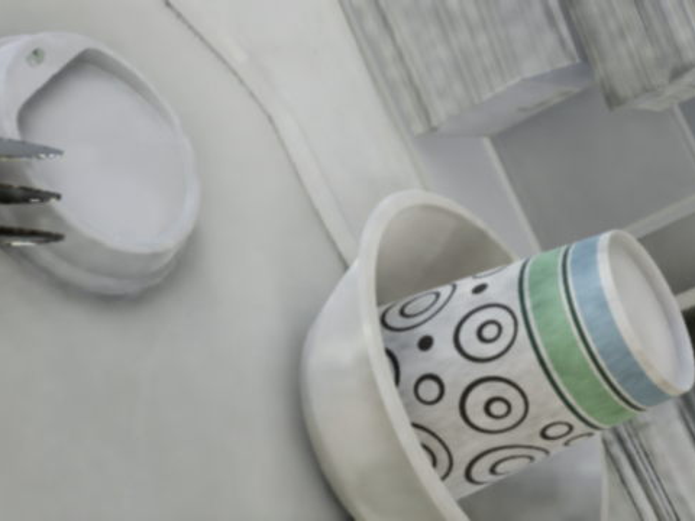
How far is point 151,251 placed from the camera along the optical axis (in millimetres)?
322

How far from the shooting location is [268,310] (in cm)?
38.8

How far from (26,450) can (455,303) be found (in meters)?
0.153

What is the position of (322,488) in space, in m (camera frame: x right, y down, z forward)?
(-0.009, 0.080, 0.369)

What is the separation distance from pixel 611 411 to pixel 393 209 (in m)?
0.103

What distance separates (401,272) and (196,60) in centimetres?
11.8

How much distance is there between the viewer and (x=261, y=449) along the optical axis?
0.353 metres

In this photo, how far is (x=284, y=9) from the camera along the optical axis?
0.491 metres

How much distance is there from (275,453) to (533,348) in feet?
0.308

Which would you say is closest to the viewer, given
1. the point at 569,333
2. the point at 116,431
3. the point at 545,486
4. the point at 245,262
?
the point at 116,431

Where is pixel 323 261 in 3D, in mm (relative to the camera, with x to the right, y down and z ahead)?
(-10, 0, 431)

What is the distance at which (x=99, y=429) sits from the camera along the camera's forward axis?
30.2cm

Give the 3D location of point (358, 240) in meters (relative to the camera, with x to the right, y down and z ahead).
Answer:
(0.005, -0.008, 0.454)

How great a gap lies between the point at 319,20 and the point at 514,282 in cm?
21.3

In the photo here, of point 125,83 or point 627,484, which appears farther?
point 627,484

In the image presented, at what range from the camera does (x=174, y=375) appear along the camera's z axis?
0.335 meters

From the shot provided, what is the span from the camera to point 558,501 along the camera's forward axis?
16.26 inches

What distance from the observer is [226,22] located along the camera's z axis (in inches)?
17.55

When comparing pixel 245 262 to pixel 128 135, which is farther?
pixel 245 262

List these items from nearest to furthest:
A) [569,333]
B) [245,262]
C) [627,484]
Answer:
1. [569,333]
2. [245,262]
3. [627,484]

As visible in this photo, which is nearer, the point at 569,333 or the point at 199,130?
the point at 569,333

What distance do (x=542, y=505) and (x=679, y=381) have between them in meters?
0.086

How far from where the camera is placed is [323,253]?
1.423 feet
